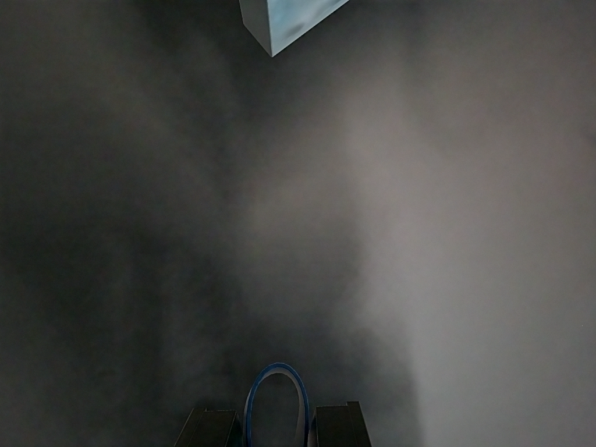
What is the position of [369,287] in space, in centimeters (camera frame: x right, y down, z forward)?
(2.9, 2.6, 19.4)

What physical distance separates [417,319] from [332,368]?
3.9cm

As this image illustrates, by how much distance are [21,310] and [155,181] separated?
0.241 ft

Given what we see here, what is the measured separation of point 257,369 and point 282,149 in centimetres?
9.0

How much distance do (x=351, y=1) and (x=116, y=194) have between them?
5.20 inches

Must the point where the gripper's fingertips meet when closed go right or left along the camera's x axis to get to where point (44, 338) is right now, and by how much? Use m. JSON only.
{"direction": "left", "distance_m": 0.093}

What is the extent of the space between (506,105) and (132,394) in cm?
19.5

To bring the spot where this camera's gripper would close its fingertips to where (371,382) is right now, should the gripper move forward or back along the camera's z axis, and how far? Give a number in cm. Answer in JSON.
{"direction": "forward", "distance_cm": 2.2}

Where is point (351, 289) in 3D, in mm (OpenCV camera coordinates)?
(22, 27, 194)

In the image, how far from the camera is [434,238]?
19.7 cm

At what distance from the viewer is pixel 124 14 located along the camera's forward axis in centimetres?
21.1

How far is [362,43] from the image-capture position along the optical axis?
0.687 ft

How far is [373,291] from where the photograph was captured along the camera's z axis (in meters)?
0.194

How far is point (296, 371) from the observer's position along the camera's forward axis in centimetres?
18.9

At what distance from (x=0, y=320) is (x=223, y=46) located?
14.5 centimetres

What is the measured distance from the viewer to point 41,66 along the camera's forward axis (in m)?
0.207

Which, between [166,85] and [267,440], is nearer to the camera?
[267,440]

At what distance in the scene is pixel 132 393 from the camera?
18.8 cm

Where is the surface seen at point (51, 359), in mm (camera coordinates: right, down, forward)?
(-97, 54, 189)

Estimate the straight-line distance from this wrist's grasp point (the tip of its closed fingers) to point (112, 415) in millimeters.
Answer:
68

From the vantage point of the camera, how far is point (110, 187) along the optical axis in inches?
7.85

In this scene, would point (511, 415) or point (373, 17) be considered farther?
point (373, 17)

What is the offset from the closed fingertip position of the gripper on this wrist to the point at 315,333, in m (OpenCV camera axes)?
(0.014, -0.029, 0.025)

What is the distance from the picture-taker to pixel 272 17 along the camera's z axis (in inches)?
2.96
